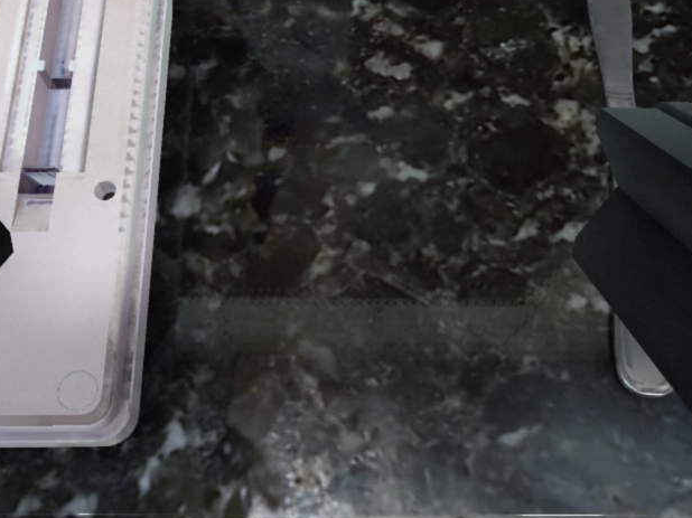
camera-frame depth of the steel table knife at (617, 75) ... 28.0 centimetres
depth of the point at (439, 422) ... 23.2 centimetres
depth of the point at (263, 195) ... 25.8 centimetres
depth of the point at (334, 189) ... 26.0 centimetres
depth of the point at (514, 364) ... 24.0 centimetres
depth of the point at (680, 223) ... 7.8 centimetres
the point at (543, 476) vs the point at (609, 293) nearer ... the point at (609, 293)
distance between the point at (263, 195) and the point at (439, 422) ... 10.1 centimetres
